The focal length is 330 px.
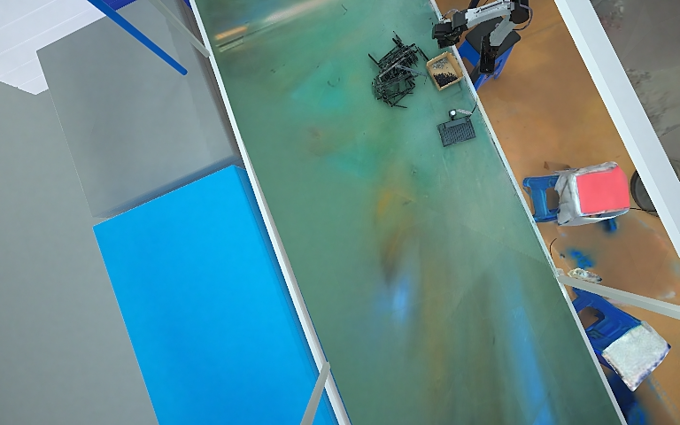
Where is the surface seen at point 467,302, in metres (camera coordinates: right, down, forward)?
(0.681, 0.482, 1.761)

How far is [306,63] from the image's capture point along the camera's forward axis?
191.4 centimetres

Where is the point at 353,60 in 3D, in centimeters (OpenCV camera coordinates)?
(7.9, -87.1, 188.4)

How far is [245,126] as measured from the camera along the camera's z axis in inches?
76.32

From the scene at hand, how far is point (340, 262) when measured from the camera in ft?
6.05

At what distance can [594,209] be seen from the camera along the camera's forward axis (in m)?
1.92

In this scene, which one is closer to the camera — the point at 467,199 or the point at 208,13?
the point at 467,199

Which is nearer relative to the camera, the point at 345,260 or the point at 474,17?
the point at 474,17

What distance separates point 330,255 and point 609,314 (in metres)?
1.78

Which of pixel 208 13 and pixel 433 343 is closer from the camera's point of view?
pixel 433 343

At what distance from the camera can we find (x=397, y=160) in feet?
6.01

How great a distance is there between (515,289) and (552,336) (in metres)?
0.30

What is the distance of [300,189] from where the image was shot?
1.89 m

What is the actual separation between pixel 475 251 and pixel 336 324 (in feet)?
2.81

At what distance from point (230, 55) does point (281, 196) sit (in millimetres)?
906

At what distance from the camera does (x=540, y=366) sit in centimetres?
170.8

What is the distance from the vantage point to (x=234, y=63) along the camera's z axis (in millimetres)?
1963

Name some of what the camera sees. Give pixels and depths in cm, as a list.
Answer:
- black ribbed panel [454, 136]: 178.1 cm
- stool [605, 185]: 192.0 cm
- tan cardboard box [452, 62]: 180.5 cm
